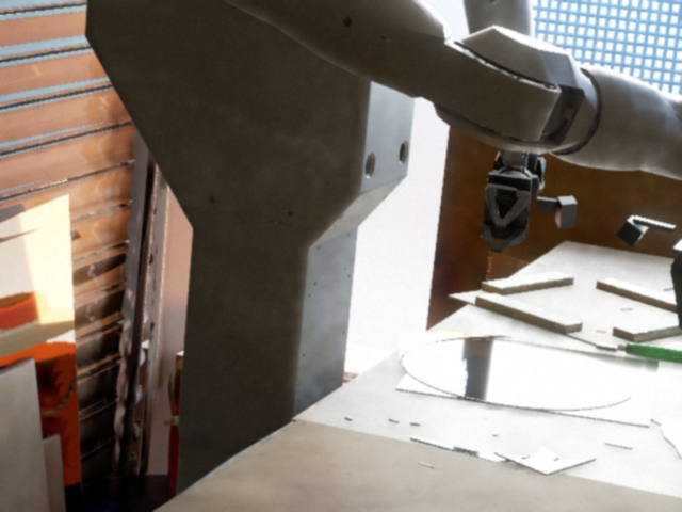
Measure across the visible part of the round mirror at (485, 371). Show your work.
Physical span ≈ 31.1 cm
Edge pixels: (401, 362), (636, 388)
Span in pixels = √((636 - 401)² + (388 - 362)²) = 236 px
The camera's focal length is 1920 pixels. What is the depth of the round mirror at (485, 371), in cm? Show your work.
Distance = focal length × physical span / span in pixels = 1920 × 31.1 / 236 = 253.0 cm
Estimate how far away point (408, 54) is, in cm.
189.6
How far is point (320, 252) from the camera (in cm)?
238.4
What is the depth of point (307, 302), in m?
2.37
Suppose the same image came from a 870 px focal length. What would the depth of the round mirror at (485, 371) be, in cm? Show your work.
Distance = focal length × physical span / span in pixels = 870 × 31.1 / 236 = 114.6 cm
